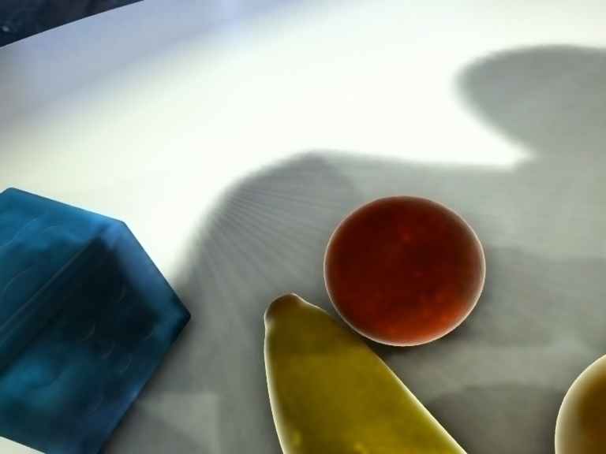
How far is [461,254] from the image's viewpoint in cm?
9.8

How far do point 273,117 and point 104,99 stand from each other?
6.36 inches

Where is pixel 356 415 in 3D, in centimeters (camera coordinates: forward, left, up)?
(7.3, -1.1, -4.0)

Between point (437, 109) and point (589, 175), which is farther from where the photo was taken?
point (437, 109)

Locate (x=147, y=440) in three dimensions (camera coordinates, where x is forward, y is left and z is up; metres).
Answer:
(0.107, 0.048, -0.066)

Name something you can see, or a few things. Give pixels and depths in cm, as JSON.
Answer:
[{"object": "small red fruit", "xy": [409, 275], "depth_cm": 9.1}]

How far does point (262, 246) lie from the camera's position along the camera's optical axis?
0.153 metres

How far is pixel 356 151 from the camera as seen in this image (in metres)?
0.188

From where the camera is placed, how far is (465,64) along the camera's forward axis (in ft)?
0.765

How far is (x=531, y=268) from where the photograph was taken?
126 millimetres

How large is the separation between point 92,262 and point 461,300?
3.91 inches

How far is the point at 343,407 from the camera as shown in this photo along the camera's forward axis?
0.244 ft

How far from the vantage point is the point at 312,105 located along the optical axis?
22.8 cm

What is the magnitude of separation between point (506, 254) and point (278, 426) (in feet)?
0.337

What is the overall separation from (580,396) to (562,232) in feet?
0.280

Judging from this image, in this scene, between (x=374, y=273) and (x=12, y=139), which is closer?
(x=374, y=273)

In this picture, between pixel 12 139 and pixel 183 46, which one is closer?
pixel 12 139

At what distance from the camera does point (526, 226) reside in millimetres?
138
